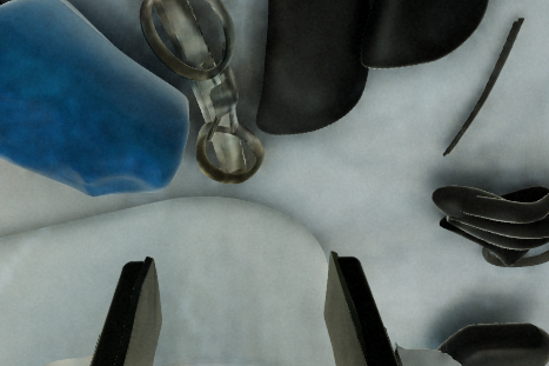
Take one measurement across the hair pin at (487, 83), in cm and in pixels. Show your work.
Actual size ≈ 4.9 cm
Opposite edges: (452, 150), (523, 17)
Size in pixels = √((523 - 452)² + (150 - 17)²) = 151 px
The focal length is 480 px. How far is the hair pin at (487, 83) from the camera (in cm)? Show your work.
Depth = focal length · actual size / size in pixels = 480 · 4.9 / 151 = 15.6 cm
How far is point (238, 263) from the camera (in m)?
0.169
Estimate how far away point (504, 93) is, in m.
0.166
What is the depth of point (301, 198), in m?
0.195
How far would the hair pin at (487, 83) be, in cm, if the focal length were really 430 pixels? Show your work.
Depth = focal length · actual size / size in pixels = 430 · 4.9 / 151 = 14.0 cm
